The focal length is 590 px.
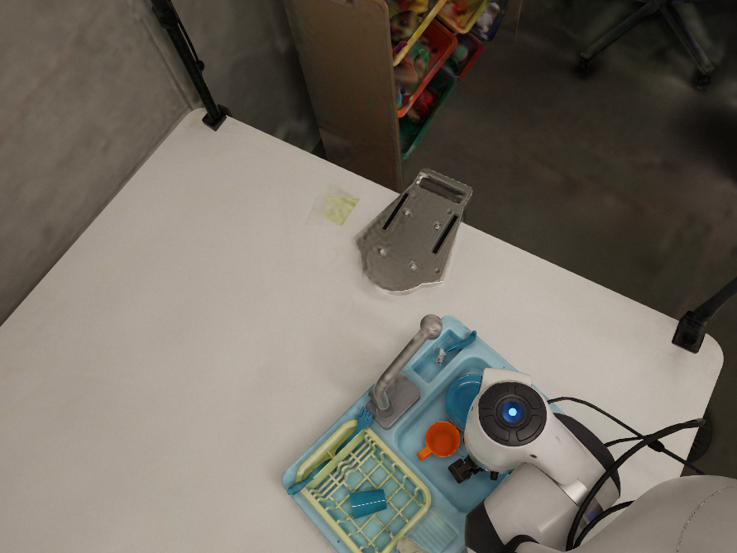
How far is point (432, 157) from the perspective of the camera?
215.2 centimetres

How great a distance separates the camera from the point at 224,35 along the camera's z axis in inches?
60.75

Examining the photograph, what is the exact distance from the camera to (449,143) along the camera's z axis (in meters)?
2.170

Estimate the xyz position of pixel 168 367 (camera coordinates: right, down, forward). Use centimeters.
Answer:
(-37.4, 17.0, 112.3)

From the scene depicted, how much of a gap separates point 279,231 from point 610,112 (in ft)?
4.934

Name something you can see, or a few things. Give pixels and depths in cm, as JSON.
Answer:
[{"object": "sticky note", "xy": [324, 212], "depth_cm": 123.0}, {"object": "light green dish rack", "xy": [317, 457], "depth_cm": 92.2}, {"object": "grey toy faucet", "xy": [396, 398], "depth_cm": 93.9}, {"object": "blue cup", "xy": [366, 498], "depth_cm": 90.9}, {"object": "grey metal plate", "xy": [398, 249], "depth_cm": 115.1}, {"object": "orange mug", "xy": [438, 436], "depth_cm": 97.5}]

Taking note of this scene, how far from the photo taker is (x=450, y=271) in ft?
3.751

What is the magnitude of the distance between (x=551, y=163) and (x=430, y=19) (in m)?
0.778

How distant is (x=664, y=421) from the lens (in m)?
0.985

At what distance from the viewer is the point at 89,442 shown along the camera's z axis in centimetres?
107.8

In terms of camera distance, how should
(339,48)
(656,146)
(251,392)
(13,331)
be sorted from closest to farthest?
(251,392) → (13,331) → (339,48) → (656,146)

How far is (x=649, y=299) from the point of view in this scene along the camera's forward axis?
1.840 meters

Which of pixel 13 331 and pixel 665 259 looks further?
pixel 665 259

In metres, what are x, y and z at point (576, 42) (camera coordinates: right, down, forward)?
(0.814, -0.917, 2.308)

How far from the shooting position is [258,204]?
4.117 ft

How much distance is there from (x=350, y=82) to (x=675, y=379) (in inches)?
42.54

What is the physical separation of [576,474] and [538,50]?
208.5cm

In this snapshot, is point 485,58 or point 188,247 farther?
point 485,58
